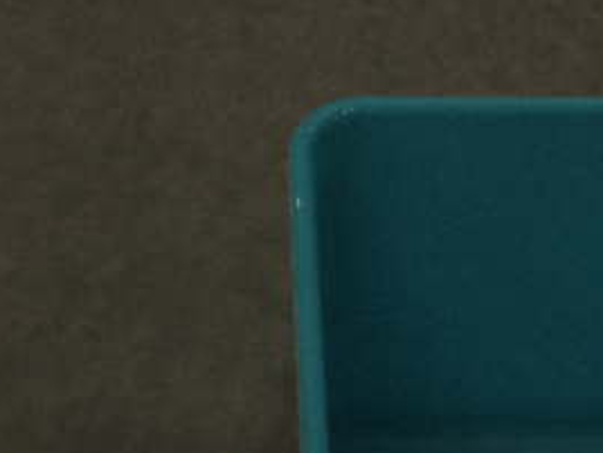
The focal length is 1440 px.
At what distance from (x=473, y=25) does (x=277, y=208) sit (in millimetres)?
91

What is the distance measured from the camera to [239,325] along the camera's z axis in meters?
0.350

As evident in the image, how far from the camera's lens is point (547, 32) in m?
0.424

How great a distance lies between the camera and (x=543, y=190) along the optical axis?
0.277m

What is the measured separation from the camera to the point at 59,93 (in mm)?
399

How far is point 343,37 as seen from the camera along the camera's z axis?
0.419 metres

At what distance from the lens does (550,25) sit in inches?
16.77

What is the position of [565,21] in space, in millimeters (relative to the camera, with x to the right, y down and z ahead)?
(76, -59, 428)

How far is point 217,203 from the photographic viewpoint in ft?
1.232

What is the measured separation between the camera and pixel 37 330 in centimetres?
34.6

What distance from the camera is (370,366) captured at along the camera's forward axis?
0.313m

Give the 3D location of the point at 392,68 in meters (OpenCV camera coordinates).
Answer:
(0.025, -0.044, 0.411)

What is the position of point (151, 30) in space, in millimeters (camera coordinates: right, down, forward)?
(-43, -56, 417)
